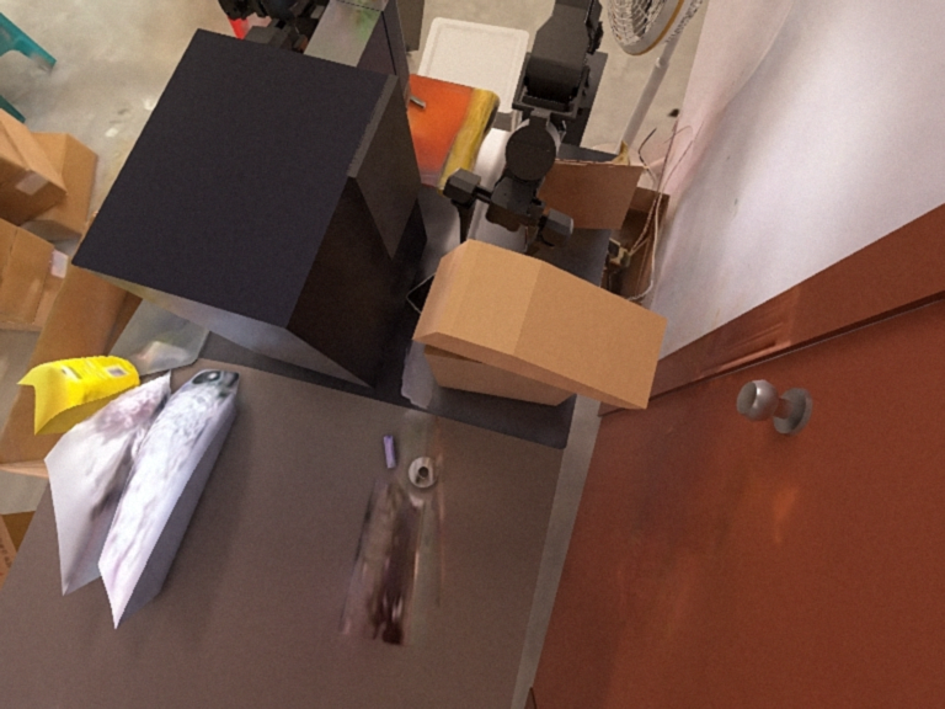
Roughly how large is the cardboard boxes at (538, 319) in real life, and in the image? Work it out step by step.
Actual size ≈ 27.2 cm
Opposite edges: (432, 285), (658, 359)
Apparent size = √((658 − 432)² + (359 − 285)²) = 238 px
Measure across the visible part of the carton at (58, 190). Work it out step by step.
Actual size ≈ 37.7 cm
Opposite edges: (53, 239), (66, 132)
Apparent size = √((66 − 53)² + (239 − 132)²) = 108 px
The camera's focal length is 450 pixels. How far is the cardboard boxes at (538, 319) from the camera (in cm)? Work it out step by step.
Depth = focal length × actual size / apparent size = 450 × 27.2 / 238 = 51.4 cm
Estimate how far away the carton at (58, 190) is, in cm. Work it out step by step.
Depth = focal length × actual size / apparent size = 450 × 37.7 / 108 = 157.1 cm
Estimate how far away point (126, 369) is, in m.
0.772
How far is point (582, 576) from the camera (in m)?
1.140
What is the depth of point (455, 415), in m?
0.767
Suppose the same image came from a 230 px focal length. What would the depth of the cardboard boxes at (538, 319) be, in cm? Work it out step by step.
Depth = focal length × actual size / apparent size = 230 × 27.2 / 238 = 26.3 cm
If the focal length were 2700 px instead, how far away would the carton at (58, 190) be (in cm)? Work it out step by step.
Depth = focal length × actual size / apparent size = 2700 × 37.7 / 108 = 942.5 cm
